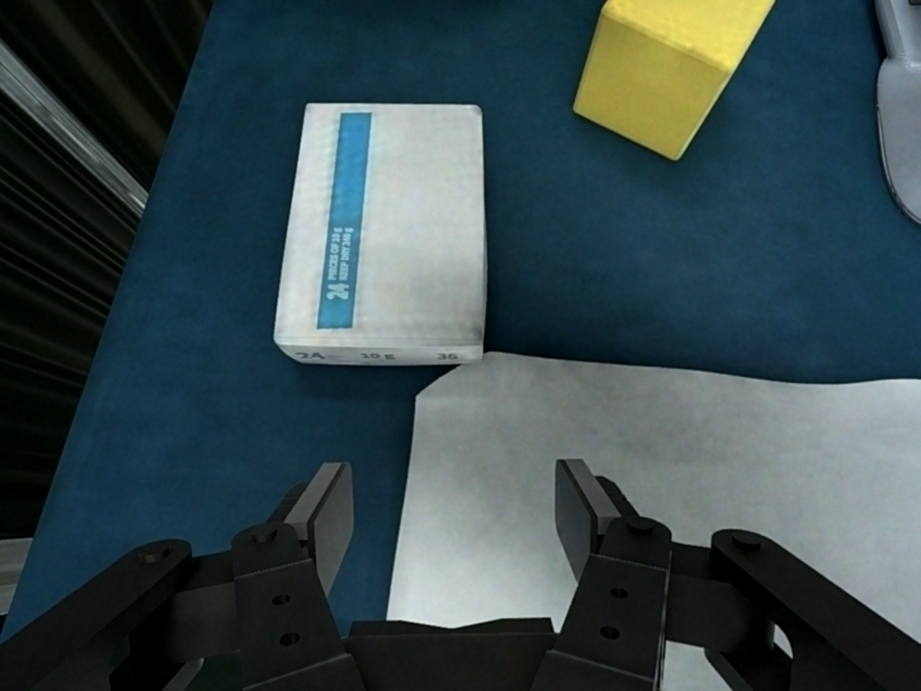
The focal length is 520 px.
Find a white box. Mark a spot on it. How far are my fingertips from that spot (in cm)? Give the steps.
Where the fingertips would meet: at (454, 496), depth ~ 14.8 cm
White box: at (373, 187), depth ~ 26.6 cm
Ahead = object depth - fingertip depth = 26.6 - 14.8 = 11.8 cm
Right of the fingertips ~ -4.2 cm
Down from the fingertips ~ -12.3 cm
Straight-line distance = sqrt(ahead**2 + right**2 + down**2) = sqrt(11.8**2 + (-4.2)**2 + (-12.3)**2) = 17.6 cm
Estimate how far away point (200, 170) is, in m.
0.310
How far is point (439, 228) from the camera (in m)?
0.260
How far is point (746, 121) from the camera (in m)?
0.324
